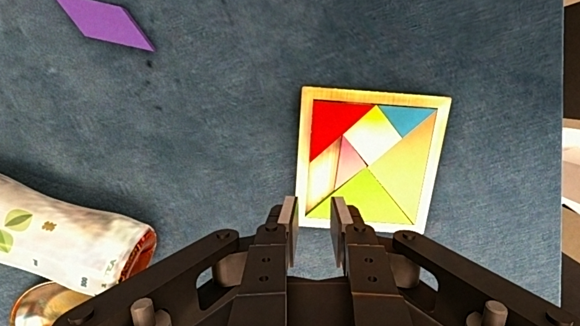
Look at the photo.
(1) Is my hand nearer to the spot at pixel (x=571, y=39) or to the spot at pixel (x=148, y=251)?
Solution: the spot at pixel (x=148, y=251)
